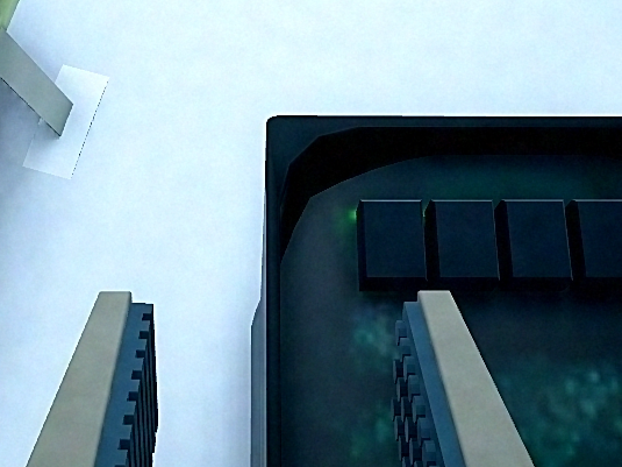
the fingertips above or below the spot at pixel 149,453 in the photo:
Above.
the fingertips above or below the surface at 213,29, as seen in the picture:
Below.
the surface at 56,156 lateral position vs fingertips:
5 cm to the left.
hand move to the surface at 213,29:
1 cm to the left, 1 cm up, 11 cm forward.
